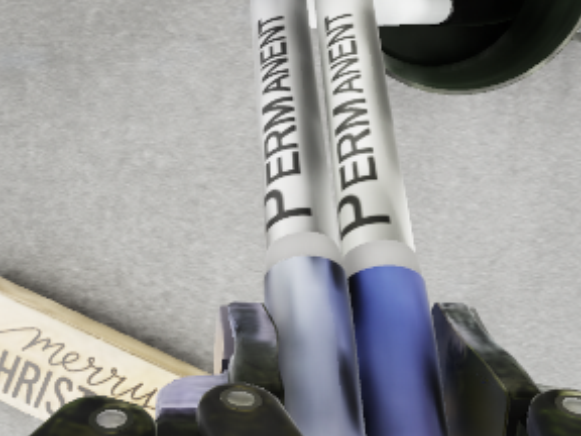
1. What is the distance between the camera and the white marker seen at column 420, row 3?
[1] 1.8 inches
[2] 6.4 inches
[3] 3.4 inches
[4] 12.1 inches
[4]
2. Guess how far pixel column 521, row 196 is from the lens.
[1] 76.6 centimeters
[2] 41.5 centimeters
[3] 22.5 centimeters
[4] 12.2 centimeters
[2]
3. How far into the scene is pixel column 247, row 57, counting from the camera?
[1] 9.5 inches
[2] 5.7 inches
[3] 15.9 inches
[3]
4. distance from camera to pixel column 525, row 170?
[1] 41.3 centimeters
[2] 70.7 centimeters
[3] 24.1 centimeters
[1]
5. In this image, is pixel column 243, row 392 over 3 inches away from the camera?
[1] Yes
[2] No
[1]
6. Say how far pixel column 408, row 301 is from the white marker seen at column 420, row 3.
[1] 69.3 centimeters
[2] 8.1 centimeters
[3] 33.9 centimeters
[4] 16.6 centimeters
[4]
